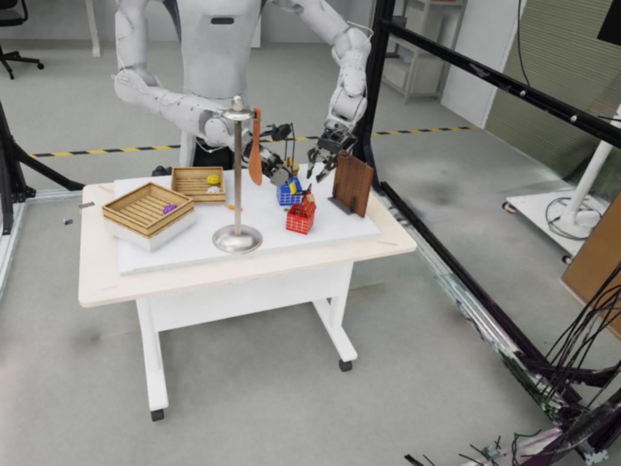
Prompt: Range to the white box located at (187, 220)? [m]
Response: 1.36

Prompt: The brown wooden paddle located at (255, 153) nearer to the lens than the surface at (336, 27)? True or false?
Response: true

Prompt: Can you estimate how far the red basket located at (301, 218) is from the wooden tray located at (148, 208)? [m]
Response: 0.46

Prompt: Judging from the image, how far is the steel stand located at (242, 244) from the brown wooden paddle located at (255, 153)? [m]
Response: 0.27

